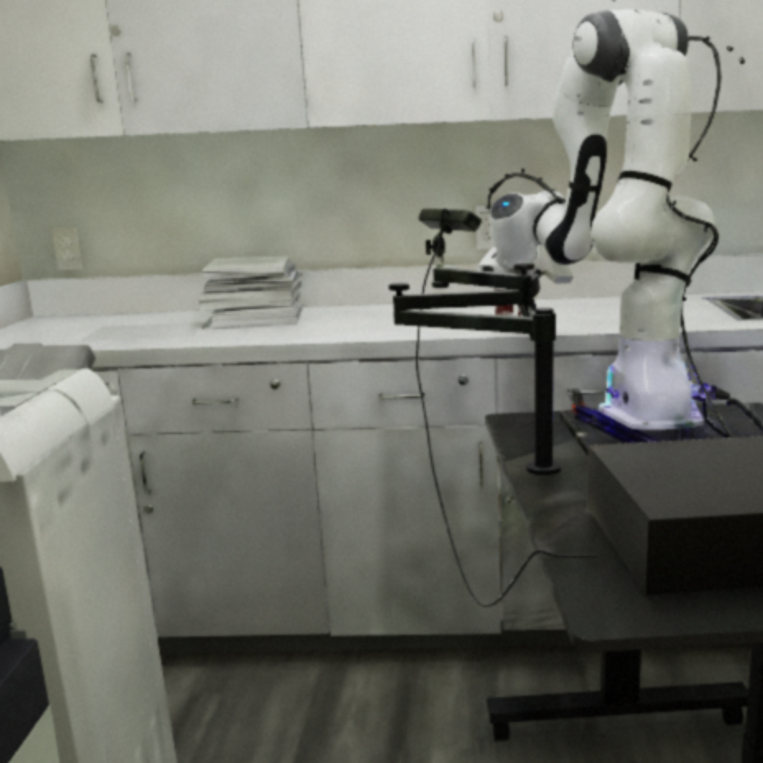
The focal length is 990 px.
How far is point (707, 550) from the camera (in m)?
1.225
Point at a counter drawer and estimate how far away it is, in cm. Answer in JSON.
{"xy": [370, 395], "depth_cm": 235.0}
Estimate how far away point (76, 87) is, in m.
2.388
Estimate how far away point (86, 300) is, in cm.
286.8
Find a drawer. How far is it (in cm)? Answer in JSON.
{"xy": [143, 403], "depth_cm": 237.1}
